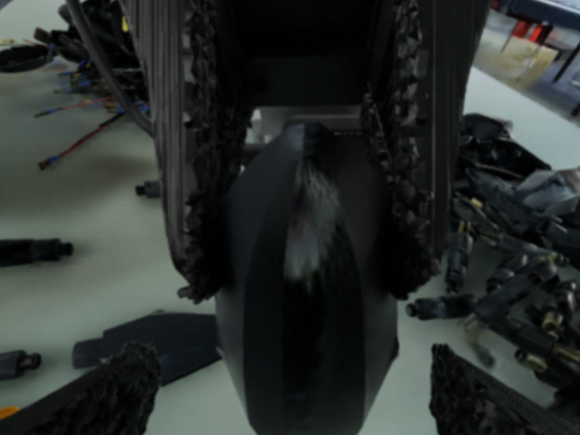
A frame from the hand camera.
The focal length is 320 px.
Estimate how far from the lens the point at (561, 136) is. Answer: 577 millimeters.
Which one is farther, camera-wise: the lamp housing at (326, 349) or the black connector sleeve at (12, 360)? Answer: The black connector sleeve.
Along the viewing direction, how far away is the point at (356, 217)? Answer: 48 millimeters.
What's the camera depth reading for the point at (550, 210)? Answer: 292 millimeters.
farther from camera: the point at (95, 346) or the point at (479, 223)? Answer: The point at (479, 223).
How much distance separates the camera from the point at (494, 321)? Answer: 246 millimeters.
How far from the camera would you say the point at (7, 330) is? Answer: 199 millimeters.
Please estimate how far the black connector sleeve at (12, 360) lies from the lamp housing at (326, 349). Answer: 205 millimeters.
